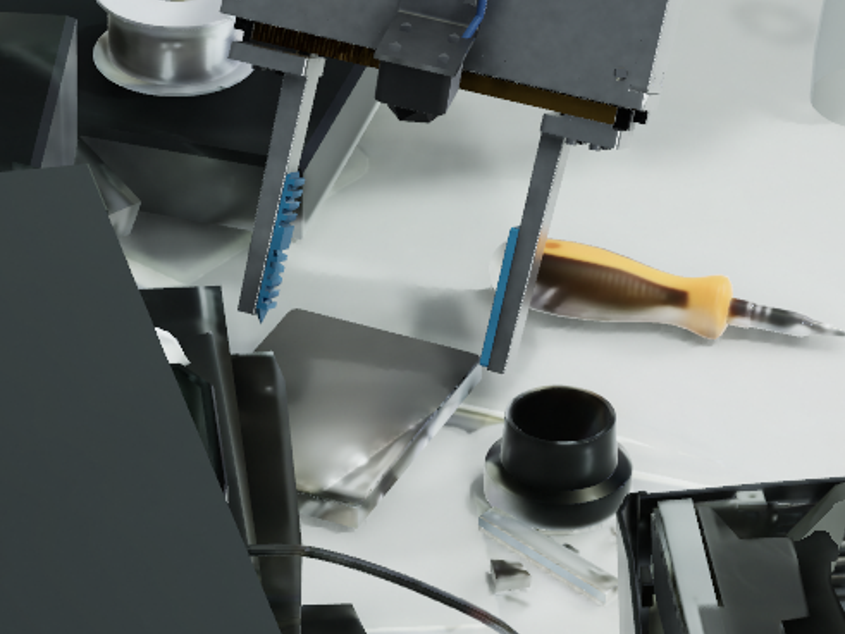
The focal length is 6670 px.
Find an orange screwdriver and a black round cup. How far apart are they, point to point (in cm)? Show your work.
Orange screwdriver: pixel (568, 271), depth ≈ 224.3 cm
Black round cup: pixel (584, 481), depth ≈ 214.2 cm
Offset in the image plane ≈ 6.7 cm
Depth offset = 224.3 − 214.2 = 10.1 cm
Straight-line distance = √(offset in the image plane² + depth offset²) = √(6.7² + 10.1²) = 12.1 cm
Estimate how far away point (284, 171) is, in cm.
219.1
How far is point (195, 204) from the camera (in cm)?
230.0
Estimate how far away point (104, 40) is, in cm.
234.8
